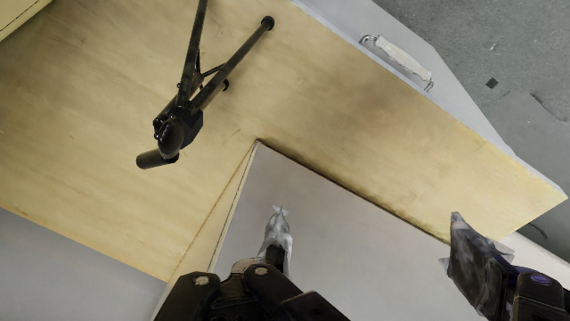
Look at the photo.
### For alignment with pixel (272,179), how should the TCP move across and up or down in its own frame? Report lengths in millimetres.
The gripper should go 62 mm left and 50 mm down.

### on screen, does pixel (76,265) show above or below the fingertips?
Pixel (76,265) appears below the fingertips in the photo.

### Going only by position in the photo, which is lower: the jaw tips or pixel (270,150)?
The jaw tips are lower in the photo.

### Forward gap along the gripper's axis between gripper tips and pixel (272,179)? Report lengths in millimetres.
251 mm.

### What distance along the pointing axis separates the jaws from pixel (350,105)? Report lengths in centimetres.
It's 32 cm.

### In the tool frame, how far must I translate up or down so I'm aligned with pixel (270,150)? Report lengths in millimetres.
You'd move 23 mm down.

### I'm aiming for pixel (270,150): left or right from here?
Going by the photo, left.

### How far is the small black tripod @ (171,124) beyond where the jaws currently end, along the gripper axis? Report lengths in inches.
4 in forward.

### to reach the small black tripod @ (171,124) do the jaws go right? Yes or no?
no

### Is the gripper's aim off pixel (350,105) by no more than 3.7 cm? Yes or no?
no

